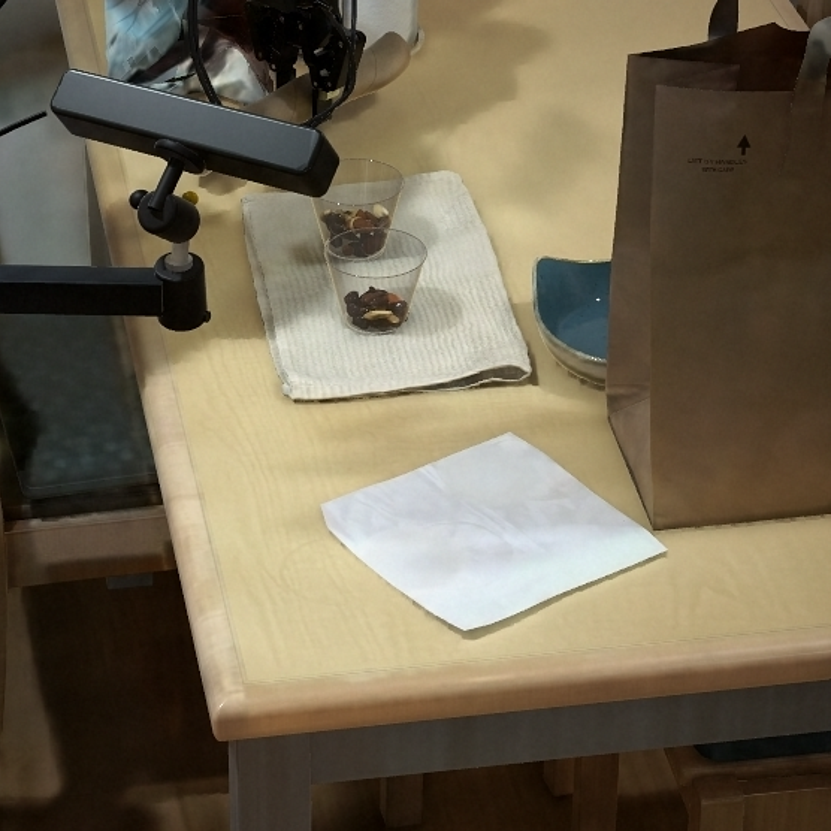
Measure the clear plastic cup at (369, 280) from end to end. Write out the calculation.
Real size ≈ 7.4 cm
Edge pixels: (331, 280), (418, 280)
Apparent size = 418 − 331 = 87 px
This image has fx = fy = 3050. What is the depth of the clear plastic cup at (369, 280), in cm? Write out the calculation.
Distance = focal length × real size ÷ apparent size = 3050 × 7.4 ÷ 87 = 259.4 cm
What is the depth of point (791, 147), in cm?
225.1
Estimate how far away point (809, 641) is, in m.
2.263
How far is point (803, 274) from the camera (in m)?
2.301
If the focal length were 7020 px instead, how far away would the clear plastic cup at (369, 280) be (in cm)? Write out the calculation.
Distance = focal length × real size ÷ apparent size = 7020 × 7.4 ÷ 87 = 597.1 cm
